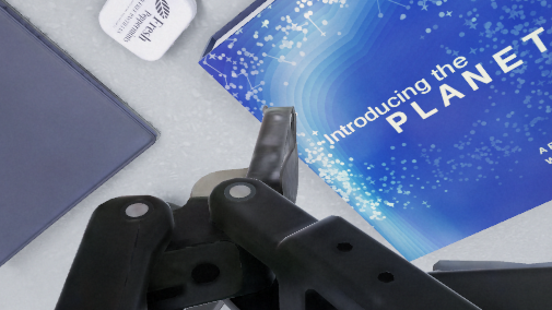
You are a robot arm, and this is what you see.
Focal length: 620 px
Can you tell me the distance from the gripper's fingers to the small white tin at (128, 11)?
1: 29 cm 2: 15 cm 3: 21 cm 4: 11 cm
1: 29 cm
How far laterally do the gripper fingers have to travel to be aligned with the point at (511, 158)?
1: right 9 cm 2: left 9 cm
1: right 9 cm
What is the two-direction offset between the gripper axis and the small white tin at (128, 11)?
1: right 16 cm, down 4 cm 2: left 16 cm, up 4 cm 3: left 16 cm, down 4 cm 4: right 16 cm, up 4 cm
3: left 16 cm, down 4 cm
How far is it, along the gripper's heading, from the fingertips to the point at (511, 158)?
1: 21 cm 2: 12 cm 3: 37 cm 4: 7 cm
1: 21 cm
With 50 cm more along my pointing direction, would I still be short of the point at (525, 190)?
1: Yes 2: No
2: No
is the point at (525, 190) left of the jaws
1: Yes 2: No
2: No
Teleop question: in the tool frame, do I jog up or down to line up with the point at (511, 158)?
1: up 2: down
2: down
